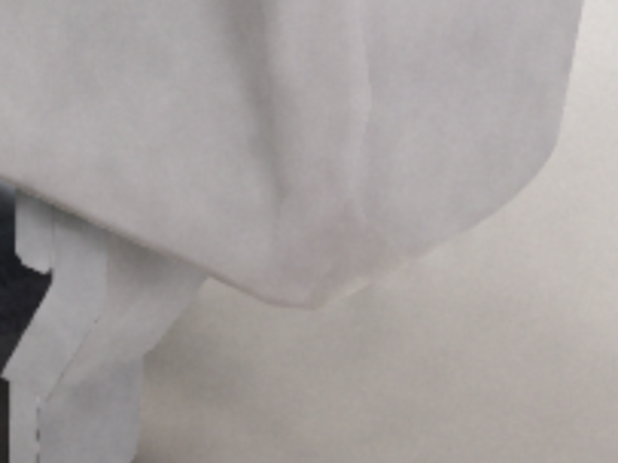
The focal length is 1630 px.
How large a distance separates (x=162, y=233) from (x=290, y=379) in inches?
3.99

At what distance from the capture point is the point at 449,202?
0.148 metres

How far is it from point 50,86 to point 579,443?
0.117 metres

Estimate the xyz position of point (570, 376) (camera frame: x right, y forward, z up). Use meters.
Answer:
(0.041, 0.260, -0.023)

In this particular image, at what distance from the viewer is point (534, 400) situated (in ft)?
0.826

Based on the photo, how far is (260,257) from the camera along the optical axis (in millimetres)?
145

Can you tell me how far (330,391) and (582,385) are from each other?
0.041 metres

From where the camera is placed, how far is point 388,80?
134 mm

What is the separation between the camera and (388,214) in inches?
5.52

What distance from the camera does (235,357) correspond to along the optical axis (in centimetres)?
25.5

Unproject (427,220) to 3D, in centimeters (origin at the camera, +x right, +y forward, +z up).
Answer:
(1.1, 14.6, 0.1)

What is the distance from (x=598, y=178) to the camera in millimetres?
333

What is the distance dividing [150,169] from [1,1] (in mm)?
23

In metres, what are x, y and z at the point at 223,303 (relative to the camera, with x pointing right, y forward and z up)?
(-0.014, 0.271, -0.012)

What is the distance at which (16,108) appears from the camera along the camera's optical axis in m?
0.159

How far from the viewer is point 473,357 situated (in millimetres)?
262
